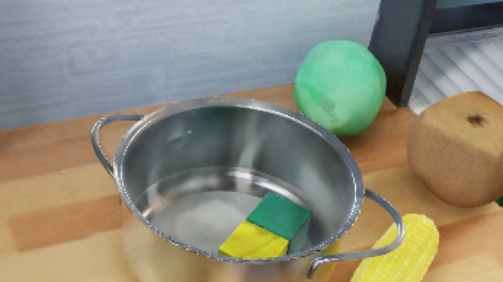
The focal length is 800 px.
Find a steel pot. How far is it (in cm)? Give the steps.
Location: (176, 154)
Opposite edges: (122, 238), (358, 166)
Apparent size = sqrt((358 - 122)**2 + (238 - 166)**2) = 247 px
True size ~ 13.7 cm
Depth = focal length * true size / apparent size = 800 * 13.7 / 247 = 44.4 cm
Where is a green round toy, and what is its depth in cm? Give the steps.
Location: (346, 106)
Opposite edges: (300, 66), (380, 106)
Apparent size = sqrt((380 - 300)**2 + (106 - 66)**2) = 89 px
True size ~ 6.2 cm
Depth = focal length * true size / apparent size = 800 * 6.2 / 89 = 55.7 cm
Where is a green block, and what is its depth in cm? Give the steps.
Location: (294, 228)
Opposite edges: (261, 200), (305, 238)
Apparent size = sqrt((305 - 261)**2 + (238 - 200)**2) = 58 px
True size ~ 3.4 cm
Depth = focal length * true size / apparent size = 800 * 3.4 / 58 = 46.9 cm
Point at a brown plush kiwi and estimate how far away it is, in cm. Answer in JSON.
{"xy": [460, 153], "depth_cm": 50.3}
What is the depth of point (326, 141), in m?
0.472
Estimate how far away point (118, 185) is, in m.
0.413
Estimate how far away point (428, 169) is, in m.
0.520
